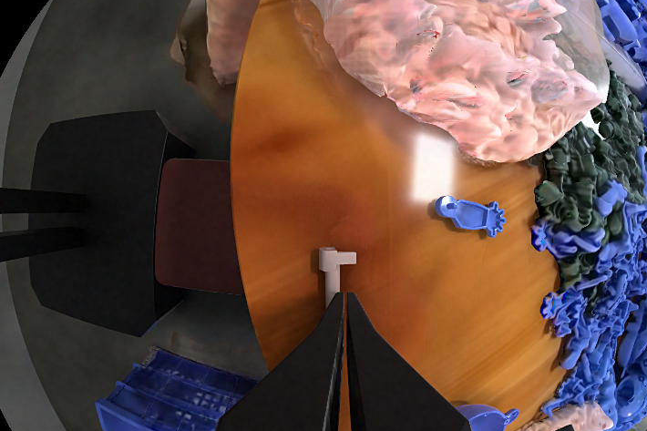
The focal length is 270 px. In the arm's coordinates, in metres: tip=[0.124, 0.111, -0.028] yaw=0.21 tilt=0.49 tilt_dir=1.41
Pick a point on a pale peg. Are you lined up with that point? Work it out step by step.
Pale peg: pixel (332, 260)
Where the gripper would land: (340, 295)
Offset right in the image ≈ -0.005 m
Offset up in the image ≈ 0.019 m
Image right, in the arm's axes = (cos(yaw), sin(yaw)) = (cos(0.21), sin(0.21)) = (0.978, 0.208)
Image up, in the arm's axes = (-sin(yaw), cos(yaw)) = (-0.208, 0.978)
Move = offset right × image right + offset up × image up = -0.005 × (0.978, 0.208) + 0.019 × (-0.208, 0.978) = (-0.009, 0.018) m
Goal = tip + move = (0.124, 0.111) + (-0.009, 0.018) = (0.115, 0.129) m
Distance to move = √((-0.009)² + 0.018²) = 0.02012 m
Lined up (within 0.02 m)? 0.02012 ≥ 0.02, so no
